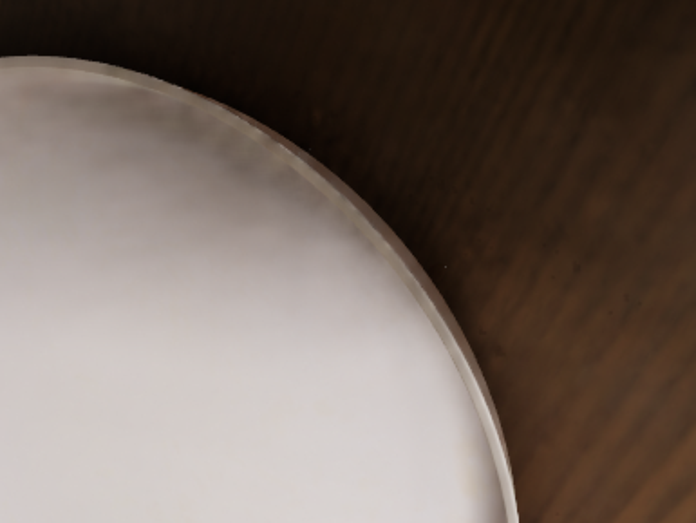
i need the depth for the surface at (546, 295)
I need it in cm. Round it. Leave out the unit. 20
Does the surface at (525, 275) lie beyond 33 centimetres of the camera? No.
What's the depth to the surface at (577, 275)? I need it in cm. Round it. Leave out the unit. 19
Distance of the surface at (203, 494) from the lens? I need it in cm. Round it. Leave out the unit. 25
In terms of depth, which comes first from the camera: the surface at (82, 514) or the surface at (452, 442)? surface at (452, 442)
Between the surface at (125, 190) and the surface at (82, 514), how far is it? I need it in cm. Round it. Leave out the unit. 9
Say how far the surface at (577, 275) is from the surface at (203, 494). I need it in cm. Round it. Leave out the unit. 10
